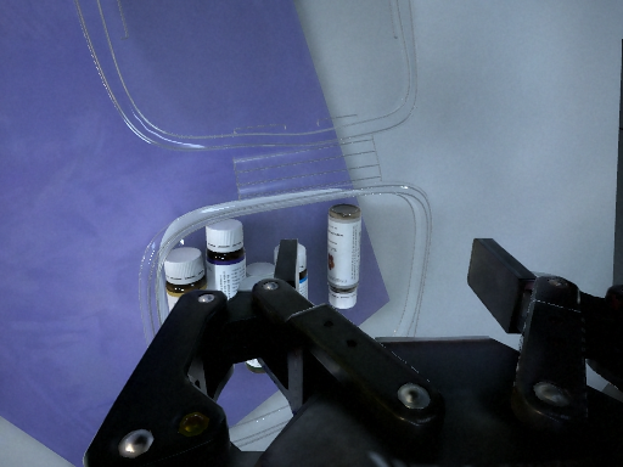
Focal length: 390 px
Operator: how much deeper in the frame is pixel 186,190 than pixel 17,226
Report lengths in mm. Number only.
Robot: 37
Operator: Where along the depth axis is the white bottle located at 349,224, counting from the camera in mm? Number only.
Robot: 269
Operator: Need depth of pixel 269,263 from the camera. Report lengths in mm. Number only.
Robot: 265
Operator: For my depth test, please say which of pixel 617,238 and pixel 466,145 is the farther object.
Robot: pixel 617,238
